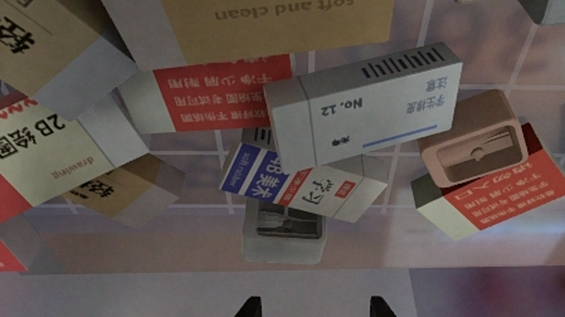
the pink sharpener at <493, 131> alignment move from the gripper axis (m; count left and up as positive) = (-0.051, 0.047)
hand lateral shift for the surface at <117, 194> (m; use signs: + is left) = 0.063
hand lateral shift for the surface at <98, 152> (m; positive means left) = 0.057
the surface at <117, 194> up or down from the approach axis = up
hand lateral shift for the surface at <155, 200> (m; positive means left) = 0.052
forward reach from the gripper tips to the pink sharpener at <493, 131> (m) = 0.021
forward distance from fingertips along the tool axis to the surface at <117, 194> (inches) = 1.0
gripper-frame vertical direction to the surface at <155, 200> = up
